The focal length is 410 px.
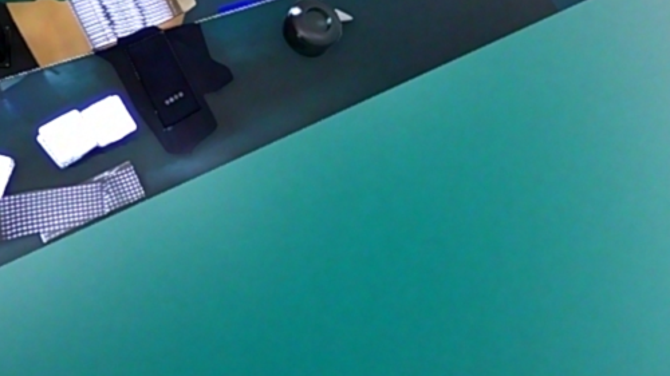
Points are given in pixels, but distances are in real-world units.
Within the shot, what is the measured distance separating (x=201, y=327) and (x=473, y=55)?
870mm

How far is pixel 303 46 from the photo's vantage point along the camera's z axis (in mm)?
1474

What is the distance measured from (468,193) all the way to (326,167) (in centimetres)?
33.3

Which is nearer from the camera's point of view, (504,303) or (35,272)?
(35,272)

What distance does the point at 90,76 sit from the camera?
3.619ft

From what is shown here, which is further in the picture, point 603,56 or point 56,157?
point 603,56

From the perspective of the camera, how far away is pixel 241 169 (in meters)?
0.715

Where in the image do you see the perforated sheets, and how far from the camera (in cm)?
[66,208], 101.5 cm

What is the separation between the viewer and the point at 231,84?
135.4 cm

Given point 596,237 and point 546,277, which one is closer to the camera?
point 546,277

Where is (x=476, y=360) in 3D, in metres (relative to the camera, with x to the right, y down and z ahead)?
(0.232, 0.310, 0.900)

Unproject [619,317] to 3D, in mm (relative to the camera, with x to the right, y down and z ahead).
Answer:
(569, 263, 1122)

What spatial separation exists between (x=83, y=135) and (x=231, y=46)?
619mm

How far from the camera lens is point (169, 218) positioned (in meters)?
0.634

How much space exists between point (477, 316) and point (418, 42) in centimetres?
126.8

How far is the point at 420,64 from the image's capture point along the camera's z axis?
5.970 feet

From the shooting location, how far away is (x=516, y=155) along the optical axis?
107.3 cm

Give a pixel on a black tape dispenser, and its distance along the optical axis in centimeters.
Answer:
[300,30], 143.6 centimeters

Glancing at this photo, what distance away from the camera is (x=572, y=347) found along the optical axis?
1033 mm
